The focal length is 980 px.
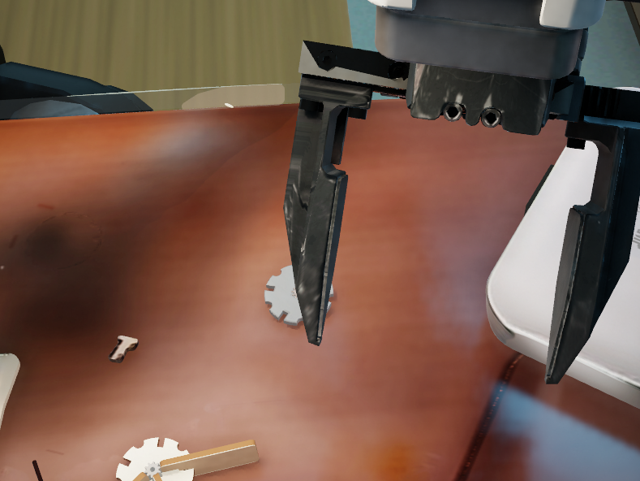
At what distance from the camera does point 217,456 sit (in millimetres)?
355

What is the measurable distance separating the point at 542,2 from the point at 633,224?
4.32 inches

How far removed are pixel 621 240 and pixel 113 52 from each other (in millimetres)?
727

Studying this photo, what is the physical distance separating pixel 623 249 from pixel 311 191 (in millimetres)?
91

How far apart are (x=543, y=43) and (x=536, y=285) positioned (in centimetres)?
19.5

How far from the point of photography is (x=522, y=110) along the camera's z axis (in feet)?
0.84

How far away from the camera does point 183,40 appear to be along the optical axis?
931mm

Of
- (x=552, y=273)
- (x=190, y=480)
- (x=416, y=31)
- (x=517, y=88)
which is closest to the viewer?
(x=416, y=31)

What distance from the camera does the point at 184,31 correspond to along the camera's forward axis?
93.8cm

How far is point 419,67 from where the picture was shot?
0.26 metres

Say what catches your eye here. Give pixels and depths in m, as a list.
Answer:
- partly assembled paddle wheel (181, 468): 0.356 m
- small scrap (126, 344): 0.394 m

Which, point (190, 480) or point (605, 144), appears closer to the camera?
point (605, 144)

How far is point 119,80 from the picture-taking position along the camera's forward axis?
0.90 m

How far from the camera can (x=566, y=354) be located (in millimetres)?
286

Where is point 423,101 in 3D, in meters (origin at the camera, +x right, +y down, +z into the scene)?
(0.027, -0.037, 0.259)

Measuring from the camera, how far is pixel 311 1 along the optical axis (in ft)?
3.13

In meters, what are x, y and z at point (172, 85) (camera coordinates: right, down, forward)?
(-0.135, -0.141, 0.897)
